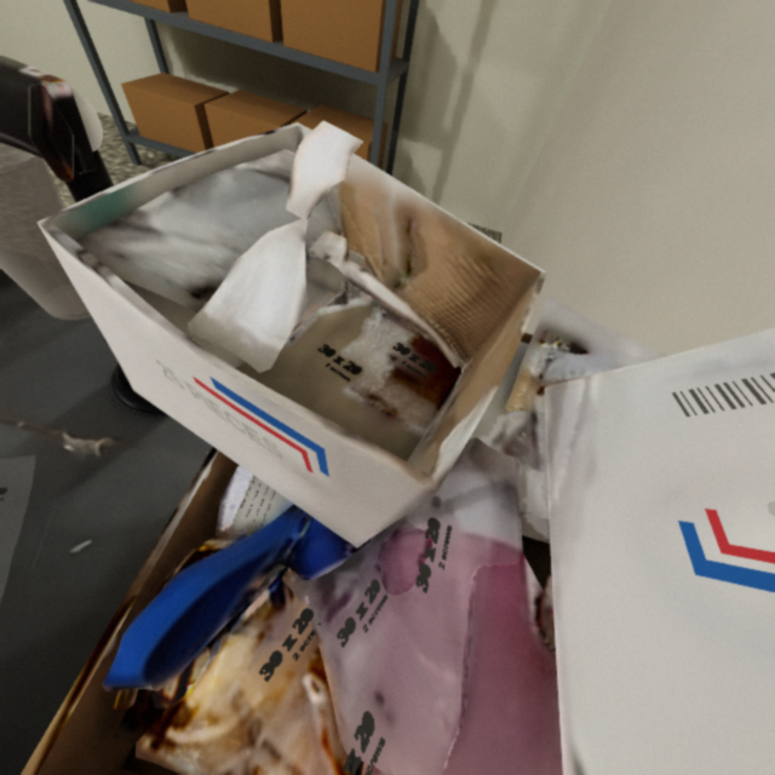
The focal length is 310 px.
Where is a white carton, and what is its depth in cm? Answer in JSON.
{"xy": [377, 382], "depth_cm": 16.9}
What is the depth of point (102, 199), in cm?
9.9
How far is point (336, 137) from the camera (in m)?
0.103
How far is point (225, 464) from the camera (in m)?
0.162
